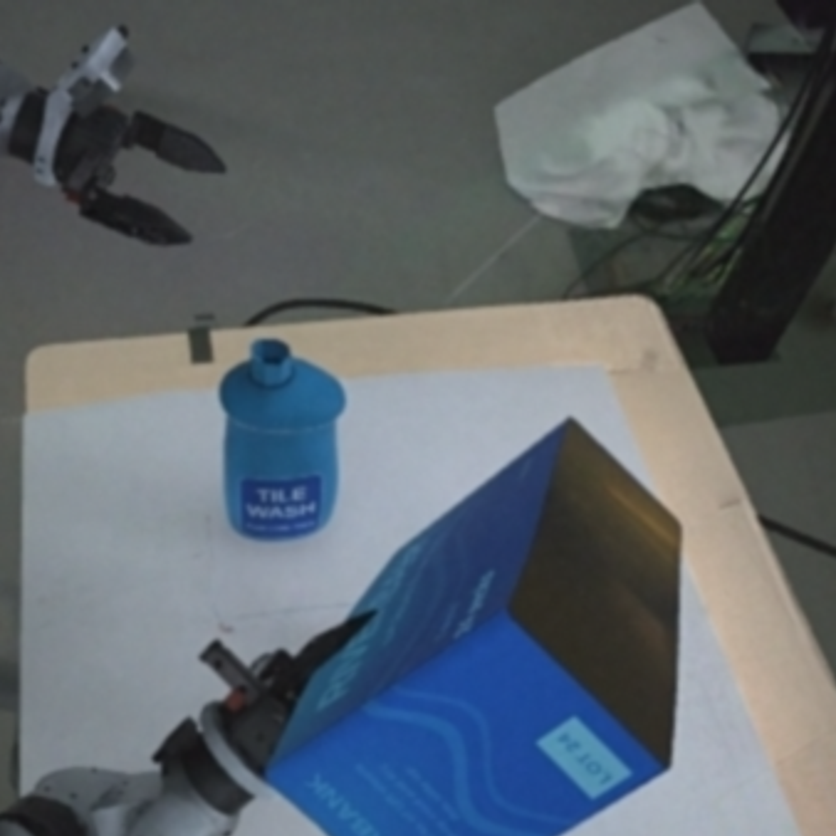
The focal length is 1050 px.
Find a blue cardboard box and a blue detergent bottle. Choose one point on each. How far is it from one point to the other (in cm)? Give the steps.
Blue cardboard box: pixel (411, 733), depth ≈ 48.0 cm
Blue detergent bottle: pixel (268, 426), depth ≈ 68.5 cm
Offset across the image ≈ 16.1 cm
Depth offset = 68.5 - 48.0 = 20.5 cm
Straight-line distance = sqrt(offset across the image^2 + depth offset^2) = sqrt(16.1^2 + 20.5^2) = 26.1 cm
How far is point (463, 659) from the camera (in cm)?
45.7
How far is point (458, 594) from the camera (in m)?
0.520
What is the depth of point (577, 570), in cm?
51.8
